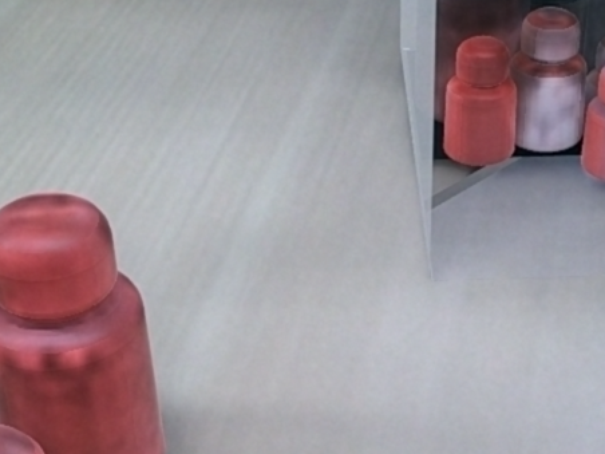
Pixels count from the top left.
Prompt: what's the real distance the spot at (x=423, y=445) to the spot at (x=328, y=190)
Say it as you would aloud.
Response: Ninety millimetres

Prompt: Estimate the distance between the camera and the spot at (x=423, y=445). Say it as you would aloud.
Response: Two hundred fifty-one millimetres

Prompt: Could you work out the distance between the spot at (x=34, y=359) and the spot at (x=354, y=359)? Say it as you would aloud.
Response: Seventy-four millimetres

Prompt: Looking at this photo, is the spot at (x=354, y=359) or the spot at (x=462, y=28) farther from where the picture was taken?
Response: The spot at (x=462, y=28)

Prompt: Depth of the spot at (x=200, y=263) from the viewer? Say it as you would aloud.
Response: Three hundred three millimetres

